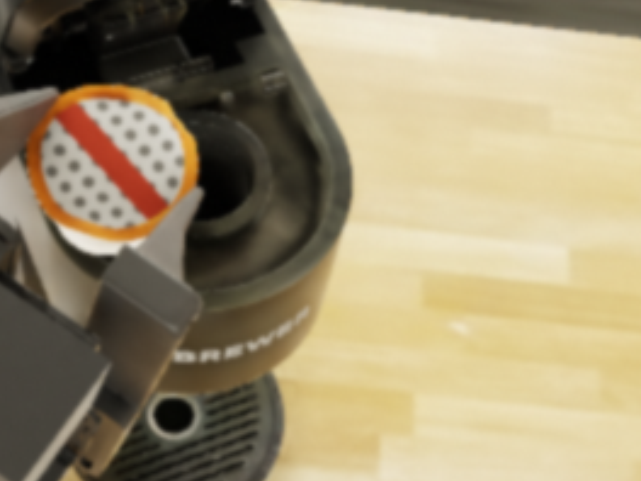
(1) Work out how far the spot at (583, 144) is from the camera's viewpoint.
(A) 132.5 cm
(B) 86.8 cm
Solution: B
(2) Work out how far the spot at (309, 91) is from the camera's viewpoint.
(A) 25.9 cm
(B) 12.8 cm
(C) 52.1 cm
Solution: C
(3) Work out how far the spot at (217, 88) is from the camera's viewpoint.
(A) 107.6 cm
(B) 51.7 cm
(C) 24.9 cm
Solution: B
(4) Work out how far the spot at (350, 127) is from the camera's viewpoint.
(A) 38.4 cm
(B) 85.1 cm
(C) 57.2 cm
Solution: B
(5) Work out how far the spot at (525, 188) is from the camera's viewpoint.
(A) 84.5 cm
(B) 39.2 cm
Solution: A
